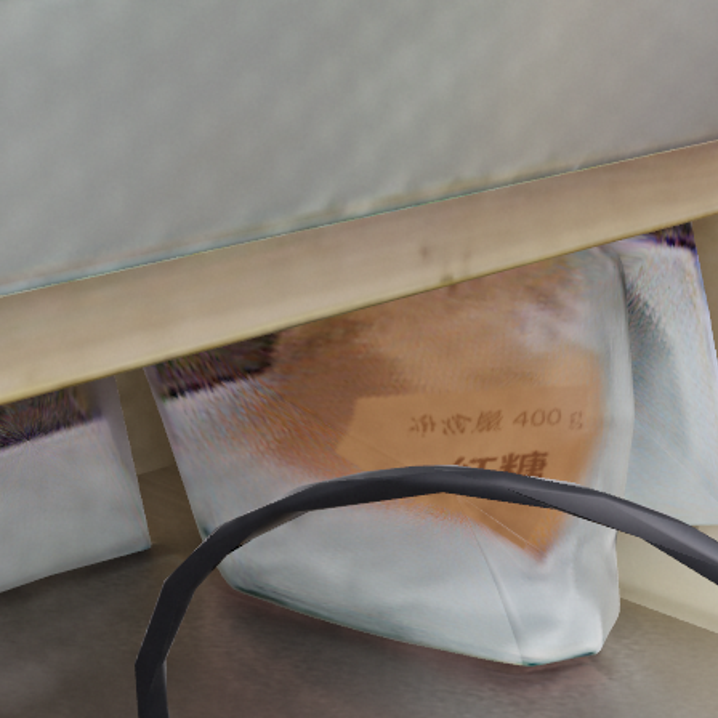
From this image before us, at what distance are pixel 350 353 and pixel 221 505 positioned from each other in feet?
0.32

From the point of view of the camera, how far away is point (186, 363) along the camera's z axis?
1.05m

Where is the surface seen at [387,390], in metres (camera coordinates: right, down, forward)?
(0.011, 0.012, 1.024)

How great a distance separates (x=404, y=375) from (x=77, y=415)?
0.17 metres

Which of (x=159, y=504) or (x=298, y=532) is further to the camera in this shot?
(x=159, y=504)

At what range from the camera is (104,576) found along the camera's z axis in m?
1.11

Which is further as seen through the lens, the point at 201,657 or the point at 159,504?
the point at 159,504

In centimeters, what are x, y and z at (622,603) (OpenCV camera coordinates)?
(11.0, 10.2, 109.2)

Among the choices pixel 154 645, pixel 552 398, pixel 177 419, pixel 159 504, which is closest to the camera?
pixel 154 645

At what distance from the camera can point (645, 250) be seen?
3.284 ft

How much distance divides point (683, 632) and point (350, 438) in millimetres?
160

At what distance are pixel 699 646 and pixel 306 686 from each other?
163 mm

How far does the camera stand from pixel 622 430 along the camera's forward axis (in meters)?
1.01

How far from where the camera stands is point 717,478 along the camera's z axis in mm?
1030

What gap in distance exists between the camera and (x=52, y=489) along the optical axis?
1.10 m

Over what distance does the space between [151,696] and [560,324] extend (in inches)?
20.80

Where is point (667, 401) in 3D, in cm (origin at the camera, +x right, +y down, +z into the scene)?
(12.0, 1.7, 102.5)

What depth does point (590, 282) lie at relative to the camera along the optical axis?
3.303 ft

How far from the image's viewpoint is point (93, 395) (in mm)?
1132

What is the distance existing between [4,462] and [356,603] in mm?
164

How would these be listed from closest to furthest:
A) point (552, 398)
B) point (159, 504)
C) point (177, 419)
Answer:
1. point (552, 398)
2. point (177, 419)
3. point (159, 504)

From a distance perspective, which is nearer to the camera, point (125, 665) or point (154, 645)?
point (154, 645)

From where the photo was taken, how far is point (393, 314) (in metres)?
1.02
